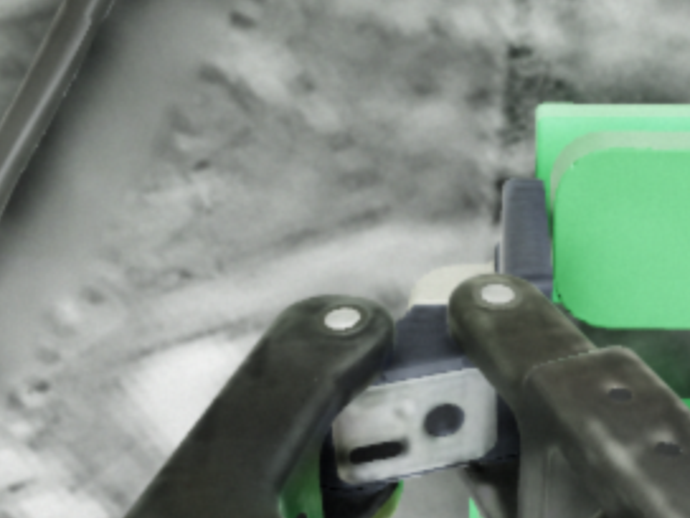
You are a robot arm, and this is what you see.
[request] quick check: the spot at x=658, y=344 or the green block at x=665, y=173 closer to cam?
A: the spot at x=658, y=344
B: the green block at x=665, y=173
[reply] B
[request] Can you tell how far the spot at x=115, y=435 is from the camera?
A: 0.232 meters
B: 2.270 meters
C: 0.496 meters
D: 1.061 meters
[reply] A
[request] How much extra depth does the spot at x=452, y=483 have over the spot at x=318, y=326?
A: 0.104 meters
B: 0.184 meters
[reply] A
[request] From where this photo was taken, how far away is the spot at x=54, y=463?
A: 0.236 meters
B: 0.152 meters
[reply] A
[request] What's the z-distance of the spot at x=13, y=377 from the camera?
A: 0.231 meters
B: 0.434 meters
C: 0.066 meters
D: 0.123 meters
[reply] A
